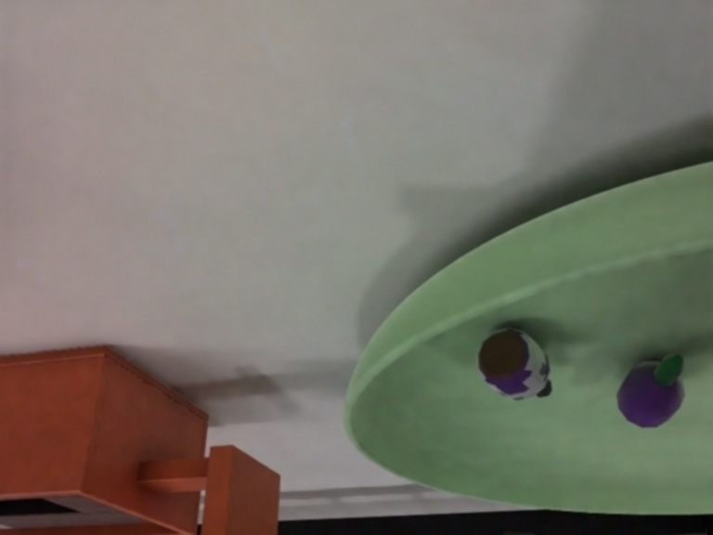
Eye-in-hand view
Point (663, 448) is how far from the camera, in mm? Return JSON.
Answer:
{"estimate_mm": 274}
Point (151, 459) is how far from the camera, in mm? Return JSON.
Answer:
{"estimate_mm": 243}
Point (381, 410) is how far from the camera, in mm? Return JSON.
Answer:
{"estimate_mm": 219}
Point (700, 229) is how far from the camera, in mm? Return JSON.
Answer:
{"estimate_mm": 116}
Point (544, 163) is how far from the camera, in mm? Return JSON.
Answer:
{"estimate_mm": 148}
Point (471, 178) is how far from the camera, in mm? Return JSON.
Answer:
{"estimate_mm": 153}
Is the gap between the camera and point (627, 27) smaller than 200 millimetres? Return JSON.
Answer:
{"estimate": true}
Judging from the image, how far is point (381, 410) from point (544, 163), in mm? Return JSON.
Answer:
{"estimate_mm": 95}
